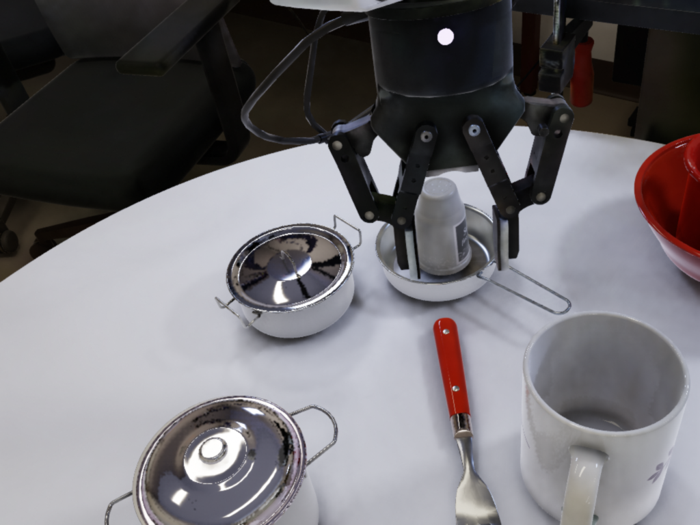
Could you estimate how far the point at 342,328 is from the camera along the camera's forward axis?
546 millimetres

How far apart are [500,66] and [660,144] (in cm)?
35.9

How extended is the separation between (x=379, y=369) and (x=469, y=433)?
87 mm

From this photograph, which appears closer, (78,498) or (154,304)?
(78,498)

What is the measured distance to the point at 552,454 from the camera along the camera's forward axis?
0.372 metres

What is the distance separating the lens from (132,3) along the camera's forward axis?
1.523 meters

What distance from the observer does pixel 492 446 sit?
45.3cm

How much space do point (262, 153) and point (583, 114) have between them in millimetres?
919

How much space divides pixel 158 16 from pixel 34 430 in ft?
3.977

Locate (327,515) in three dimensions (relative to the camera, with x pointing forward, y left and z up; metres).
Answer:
(0.435, 0.014, -0.155)

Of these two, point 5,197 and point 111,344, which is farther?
point 5,197

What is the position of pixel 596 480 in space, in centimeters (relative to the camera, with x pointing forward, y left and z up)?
(33.7, -11.6, -10.3)

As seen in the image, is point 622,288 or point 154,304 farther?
point 154,304

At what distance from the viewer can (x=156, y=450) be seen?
0.396m

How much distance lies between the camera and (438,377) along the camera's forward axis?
499mm

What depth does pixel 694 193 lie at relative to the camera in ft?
1.637

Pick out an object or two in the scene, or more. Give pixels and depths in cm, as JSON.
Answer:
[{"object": "utensil", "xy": [446, 340], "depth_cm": 50.5}, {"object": "white mug", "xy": [604, 432], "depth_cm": 34.0}, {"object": "silver lid", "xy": [260, 469], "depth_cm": 37.5}, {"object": "silver pot", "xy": [291, 325], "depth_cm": 52.8}]

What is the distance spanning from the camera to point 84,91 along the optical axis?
62.08 inches
